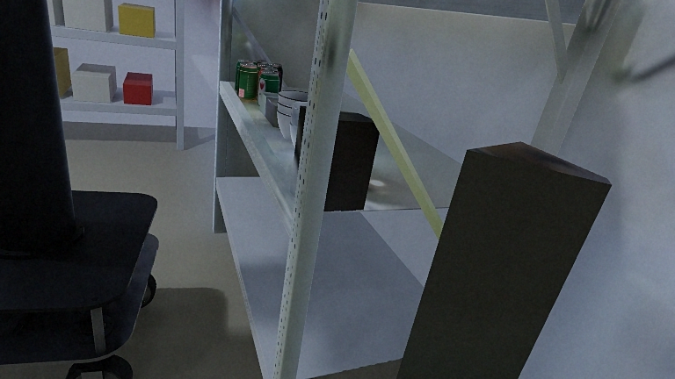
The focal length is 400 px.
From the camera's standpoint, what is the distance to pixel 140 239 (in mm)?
1043

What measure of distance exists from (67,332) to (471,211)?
0.939 meters

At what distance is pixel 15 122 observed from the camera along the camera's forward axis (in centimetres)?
80.0

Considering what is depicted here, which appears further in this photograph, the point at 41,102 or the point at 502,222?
the point at 41,102

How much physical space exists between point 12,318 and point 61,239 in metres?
0.193

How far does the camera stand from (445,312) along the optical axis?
2.206 ft

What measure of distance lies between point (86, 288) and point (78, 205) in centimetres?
39.4

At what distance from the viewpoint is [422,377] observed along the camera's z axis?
2.415 ft

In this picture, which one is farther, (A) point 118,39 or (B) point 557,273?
(A) point 118,39

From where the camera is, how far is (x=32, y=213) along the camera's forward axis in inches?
34.89

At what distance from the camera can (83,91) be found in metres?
2.404

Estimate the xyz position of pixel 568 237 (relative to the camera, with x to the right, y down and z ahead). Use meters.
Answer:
(0.330, 0.068, 0.564)

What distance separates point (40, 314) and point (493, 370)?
102.1cm

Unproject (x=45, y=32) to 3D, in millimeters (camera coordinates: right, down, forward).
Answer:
(-592, -320, 800)

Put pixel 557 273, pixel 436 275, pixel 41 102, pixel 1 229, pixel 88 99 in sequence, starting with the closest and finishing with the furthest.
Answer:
pixel 557 273, pixel 436 275, pixel 41 102, pixel 1 229, pixel 88 99

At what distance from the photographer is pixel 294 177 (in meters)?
0.719

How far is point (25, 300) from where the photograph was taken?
0.797 metres

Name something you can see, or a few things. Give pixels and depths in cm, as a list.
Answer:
- dark brown box [539, 239]: 57.9 cm
- can [243, 75]: 131.3 cm
